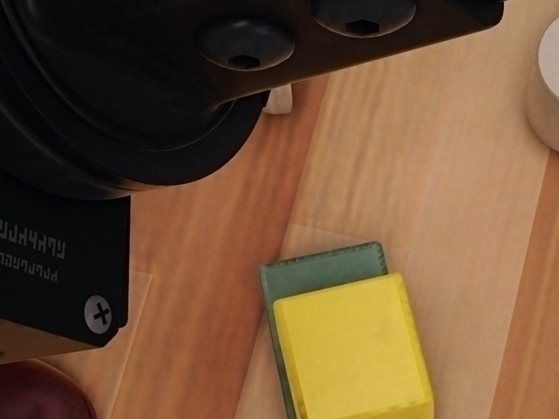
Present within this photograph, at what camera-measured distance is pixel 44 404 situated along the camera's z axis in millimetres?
388

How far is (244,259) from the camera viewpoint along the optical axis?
410mm

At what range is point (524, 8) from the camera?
0.43 metres

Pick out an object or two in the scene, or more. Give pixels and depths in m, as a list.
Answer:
- yellow block [377,377]: 0.339 m

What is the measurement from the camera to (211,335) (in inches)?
15.92

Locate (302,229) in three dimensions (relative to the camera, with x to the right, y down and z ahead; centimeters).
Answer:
(0.6, 0.5, 41.2)

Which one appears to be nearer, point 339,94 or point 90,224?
point 90,224

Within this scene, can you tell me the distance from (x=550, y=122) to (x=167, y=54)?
26.4 centimetres

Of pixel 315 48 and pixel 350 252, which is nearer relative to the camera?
pixel 315 48

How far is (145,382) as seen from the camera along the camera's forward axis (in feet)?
1.32

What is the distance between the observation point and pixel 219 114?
0.17 m

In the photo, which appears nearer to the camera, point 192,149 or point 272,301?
point 192,149

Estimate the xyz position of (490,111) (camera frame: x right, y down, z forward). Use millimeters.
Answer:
(54, -25, 420)

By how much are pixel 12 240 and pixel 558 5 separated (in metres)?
0.30

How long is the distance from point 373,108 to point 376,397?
0.350 feet

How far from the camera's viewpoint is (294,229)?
0.41m

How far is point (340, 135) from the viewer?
42.0 cm

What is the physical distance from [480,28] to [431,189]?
0.27 meters
